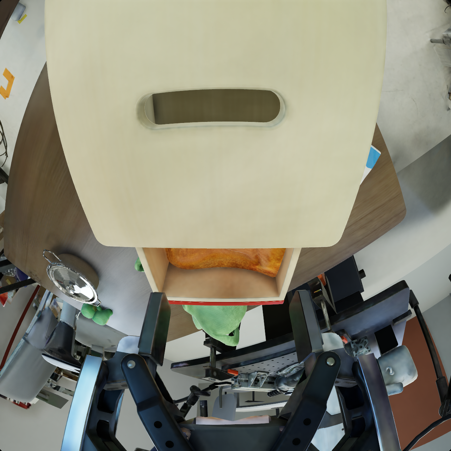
the silver pot at pixel column 78, row 265 left/right of gripper	left
the green plush toy at pixel column 102, row 318 fingertip range	38.3 centimeters
jaw tip to the silver pot lid at pixel column 86, row 295 distance	30.9 centimeters
the spot at column 161, row 28 L/R of the gripper	left
the silver pot at pixel column 78, row 265 approach depth from the fingertips	10.7 centimeters
TCP to the spot at column 245, row 73 along tool axis	1.1 centimeters
the spot at column 322, row 142 left or right of hand	right
the spot at column 161, row 28 distance from lens	5.4 centimeters
